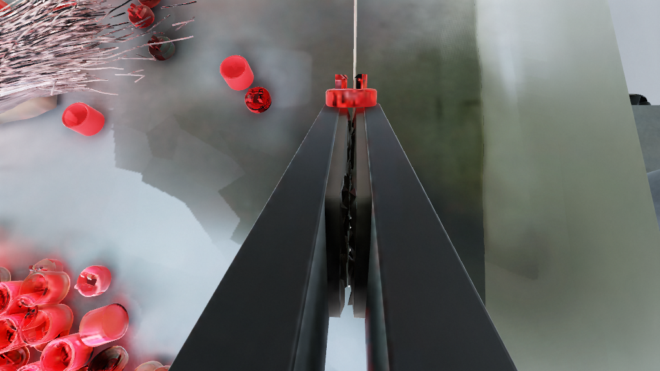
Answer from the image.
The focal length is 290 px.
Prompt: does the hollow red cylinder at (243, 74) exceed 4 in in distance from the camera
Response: Yes

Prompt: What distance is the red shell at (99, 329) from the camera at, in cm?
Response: 11.3 cm

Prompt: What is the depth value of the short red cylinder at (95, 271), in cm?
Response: 12.8 cm

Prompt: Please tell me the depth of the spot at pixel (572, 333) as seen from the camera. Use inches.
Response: 4.5 in

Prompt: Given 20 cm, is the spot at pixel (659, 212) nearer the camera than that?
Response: No

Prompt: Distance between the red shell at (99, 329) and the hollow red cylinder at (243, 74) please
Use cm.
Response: 12.5 cm

